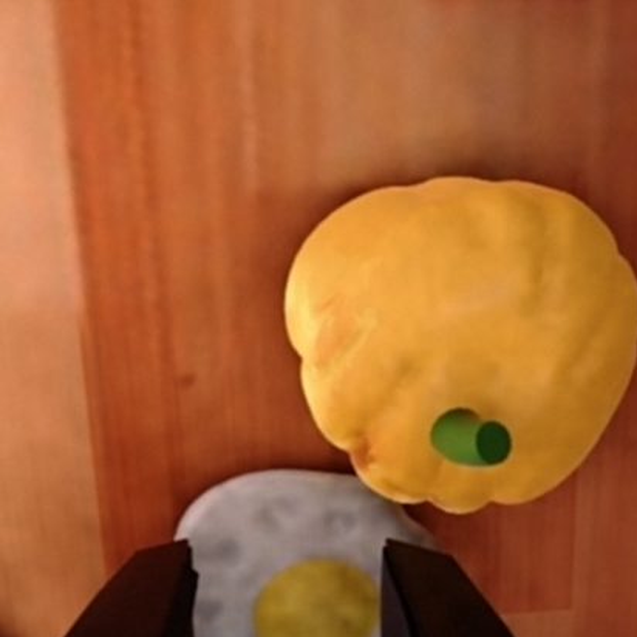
The camera is separated from point (313,359) by 16.5 cm.
In camera coordinates, the yellow toy pumpkin at (476,286) has a depth of 15.4 cm.
The distance of the yellow toy pumpkin at (476,286) from point (313,359) is about 2.7 cm.
